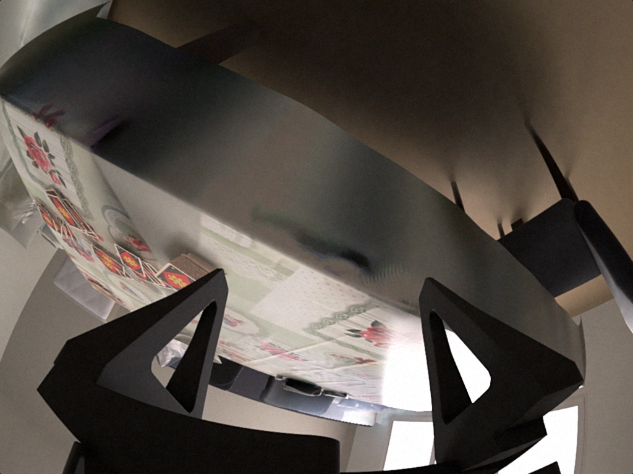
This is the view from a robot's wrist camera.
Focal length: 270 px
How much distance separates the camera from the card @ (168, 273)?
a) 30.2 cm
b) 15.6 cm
a) 30.2 cm
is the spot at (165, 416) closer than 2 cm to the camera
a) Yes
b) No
b) No
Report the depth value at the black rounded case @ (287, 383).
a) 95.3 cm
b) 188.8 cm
a) 95.3 cm
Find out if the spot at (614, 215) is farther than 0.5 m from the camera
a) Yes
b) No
a) Yes
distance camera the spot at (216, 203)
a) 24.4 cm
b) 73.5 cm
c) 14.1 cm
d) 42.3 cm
a) 24.4 cm
